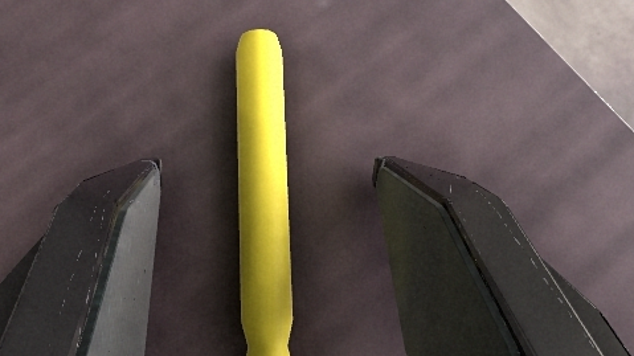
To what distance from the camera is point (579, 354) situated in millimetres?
57

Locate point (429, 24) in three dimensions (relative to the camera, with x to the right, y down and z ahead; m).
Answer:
(0.022, -0.030, 0.115)

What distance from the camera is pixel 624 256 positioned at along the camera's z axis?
0.362 feet

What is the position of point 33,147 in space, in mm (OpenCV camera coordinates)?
(-51, -5, 102)

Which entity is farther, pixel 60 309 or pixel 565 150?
pixel 565 150

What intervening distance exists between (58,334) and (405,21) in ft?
0.285

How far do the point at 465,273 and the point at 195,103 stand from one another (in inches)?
2.38

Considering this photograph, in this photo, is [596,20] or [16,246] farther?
[596,20]

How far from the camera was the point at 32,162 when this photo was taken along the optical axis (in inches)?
3.98

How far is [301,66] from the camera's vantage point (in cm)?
11.1

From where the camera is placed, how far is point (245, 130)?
99 mm

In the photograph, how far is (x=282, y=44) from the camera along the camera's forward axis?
0.365ft

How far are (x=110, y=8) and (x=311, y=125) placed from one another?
0.045 m

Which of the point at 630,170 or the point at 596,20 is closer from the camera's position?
the point at 630,170

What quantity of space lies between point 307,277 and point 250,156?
23 millimetres

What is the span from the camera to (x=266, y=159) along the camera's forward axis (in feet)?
0.320

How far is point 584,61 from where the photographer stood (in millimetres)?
966
